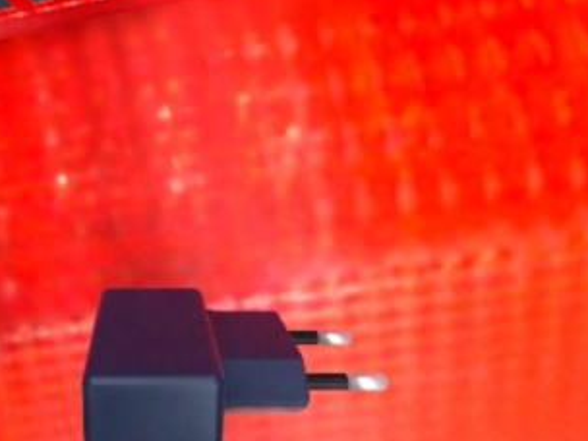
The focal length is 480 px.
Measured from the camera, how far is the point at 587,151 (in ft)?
0.609

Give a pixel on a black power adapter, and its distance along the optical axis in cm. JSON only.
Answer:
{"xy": [207, 362], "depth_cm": 9.5}

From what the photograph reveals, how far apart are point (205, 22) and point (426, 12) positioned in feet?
0.214

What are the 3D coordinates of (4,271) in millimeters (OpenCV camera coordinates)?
(-100, 18, 143)

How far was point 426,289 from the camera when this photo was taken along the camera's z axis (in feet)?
0.612

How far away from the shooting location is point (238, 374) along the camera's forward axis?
0.101 m

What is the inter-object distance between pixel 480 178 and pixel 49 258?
0.473 ft

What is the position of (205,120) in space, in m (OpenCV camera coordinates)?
(-0.030, -0.032, 0.148)

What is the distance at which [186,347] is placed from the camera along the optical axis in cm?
9.9

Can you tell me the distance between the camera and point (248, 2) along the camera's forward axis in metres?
0.142

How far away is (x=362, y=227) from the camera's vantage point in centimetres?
17.3

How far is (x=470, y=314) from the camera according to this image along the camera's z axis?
0.637 ft

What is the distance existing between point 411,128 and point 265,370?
0.097m

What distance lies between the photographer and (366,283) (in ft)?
0.591

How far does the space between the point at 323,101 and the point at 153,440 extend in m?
0.110
